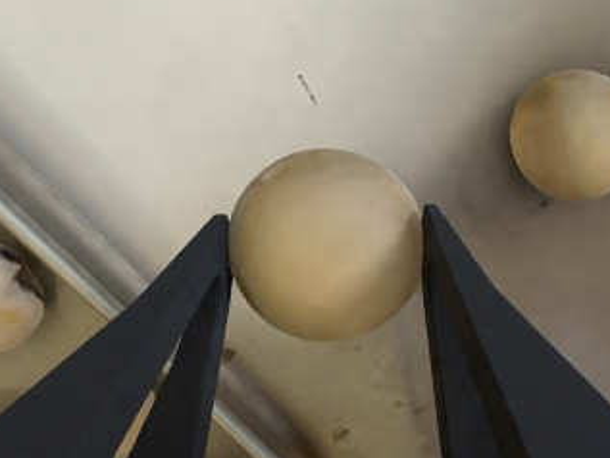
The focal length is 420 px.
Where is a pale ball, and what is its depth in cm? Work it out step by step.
Location: (584, 156)
Edges: (547, 76), (605, 194)
Apparent size = √((605 − 547)² + (194 − 76)²) = 131 px
Actual size ≈ 5.2 cm
Depth = focal length × actual size / apparent size = 420 × 5.2 / 131 = 16.7 cm
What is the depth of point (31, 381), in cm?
23.5
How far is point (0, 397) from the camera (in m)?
0.24
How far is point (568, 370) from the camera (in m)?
0.06
